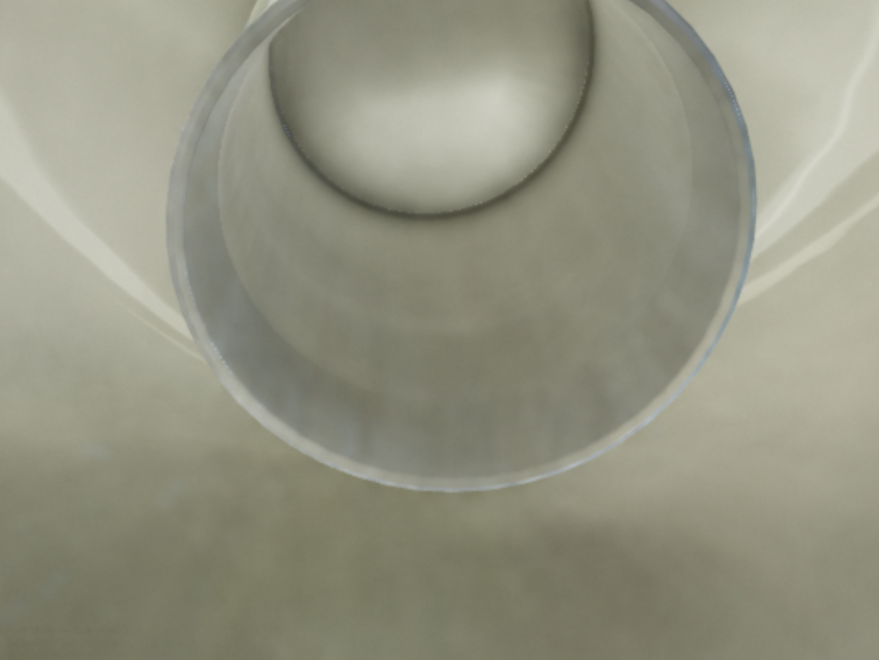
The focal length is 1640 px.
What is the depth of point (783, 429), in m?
0.376
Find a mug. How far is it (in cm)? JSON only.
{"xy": [512, 117], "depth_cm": 35.0}
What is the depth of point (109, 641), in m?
0.333
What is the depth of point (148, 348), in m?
0.386
